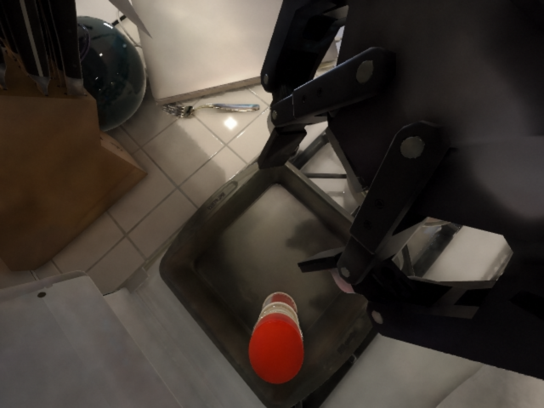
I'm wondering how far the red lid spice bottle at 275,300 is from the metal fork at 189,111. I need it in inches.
14.1
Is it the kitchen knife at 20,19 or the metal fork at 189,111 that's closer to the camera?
kitchen knife
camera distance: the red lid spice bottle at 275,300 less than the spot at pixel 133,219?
Yes
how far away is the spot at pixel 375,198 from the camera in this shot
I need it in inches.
2.4
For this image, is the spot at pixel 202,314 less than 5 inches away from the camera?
No
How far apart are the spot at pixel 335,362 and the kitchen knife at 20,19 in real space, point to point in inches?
16.4
